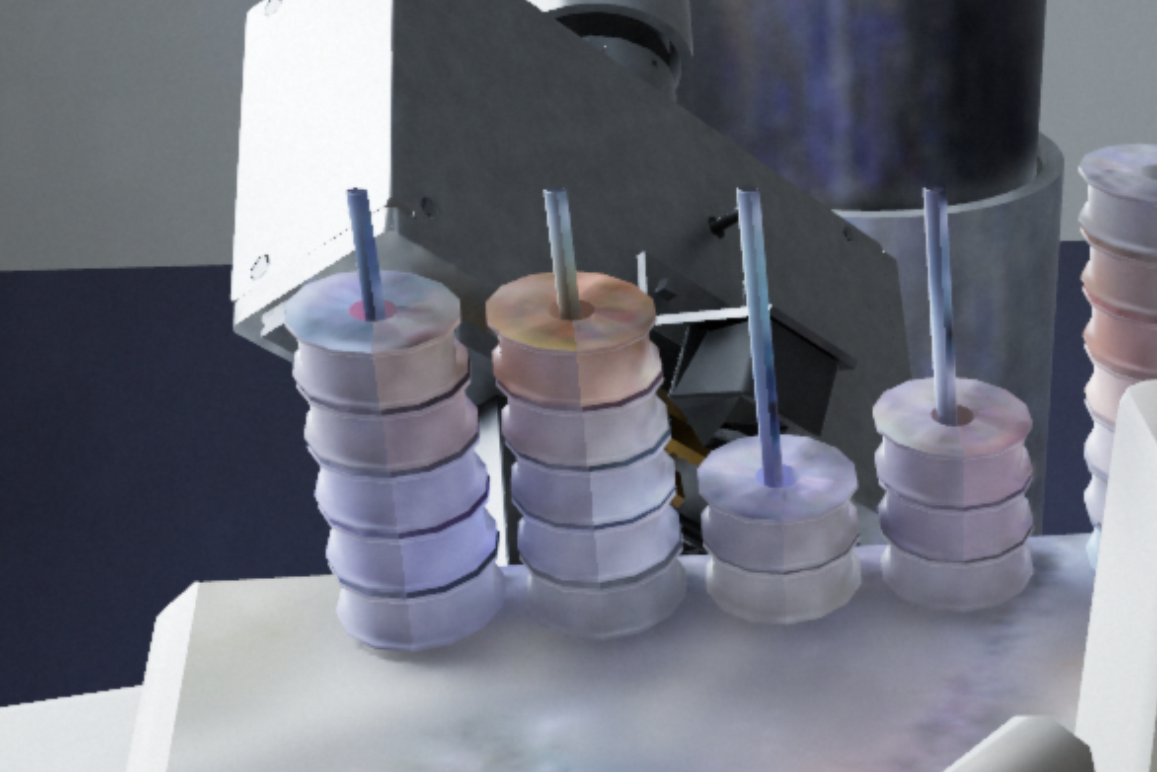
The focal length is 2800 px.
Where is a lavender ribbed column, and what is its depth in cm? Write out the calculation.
Position in the image: (539, 545)
Endpoints: (517, 539), (678, 532)
Size in the image = √((678 − 517)² + (539 − 532)²) = 161 px
Physical size ≈ 2.2 cm
Distance from the camera = focal length × physical size ÷ size in the image = 2800 × 2.2 ÷ 161 = 38.3 cm
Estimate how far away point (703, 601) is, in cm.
39.2
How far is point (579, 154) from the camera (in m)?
0.580
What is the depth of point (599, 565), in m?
0.376
